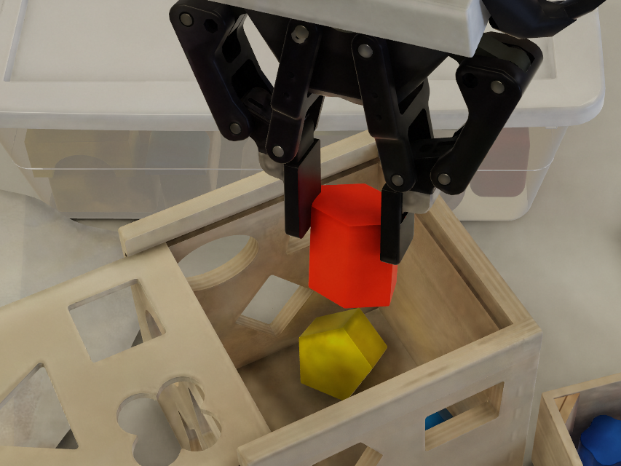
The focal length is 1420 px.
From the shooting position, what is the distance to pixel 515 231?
32.03 inches

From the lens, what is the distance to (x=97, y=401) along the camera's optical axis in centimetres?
60.0

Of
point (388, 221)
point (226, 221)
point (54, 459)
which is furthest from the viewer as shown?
point (226, 221)

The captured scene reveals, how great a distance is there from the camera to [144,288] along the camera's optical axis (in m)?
0.637

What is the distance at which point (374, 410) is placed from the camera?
0.580 meters

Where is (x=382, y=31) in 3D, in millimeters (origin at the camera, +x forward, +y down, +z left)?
(390, -55, -20)

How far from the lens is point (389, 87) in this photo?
0.499m

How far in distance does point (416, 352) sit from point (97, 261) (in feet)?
0.587

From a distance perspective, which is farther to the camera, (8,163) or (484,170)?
(8,163)

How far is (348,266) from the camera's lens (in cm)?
56.7

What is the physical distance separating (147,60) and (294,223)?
219mm

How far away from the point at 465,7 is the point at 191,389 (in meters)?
0.300

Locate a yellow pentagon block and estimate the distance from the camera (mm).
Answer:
[340,354], 715 mm

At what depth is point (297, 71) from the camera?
1.676ft

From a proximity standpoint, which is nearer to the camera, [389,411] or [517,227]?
[389,411]

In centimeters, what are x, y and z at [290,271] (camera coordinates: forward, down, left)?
(71.4, 1.9, 1.0)

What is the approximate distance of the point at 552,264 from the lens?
0.797 meters

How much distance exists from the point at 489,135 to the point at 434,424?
0.235m
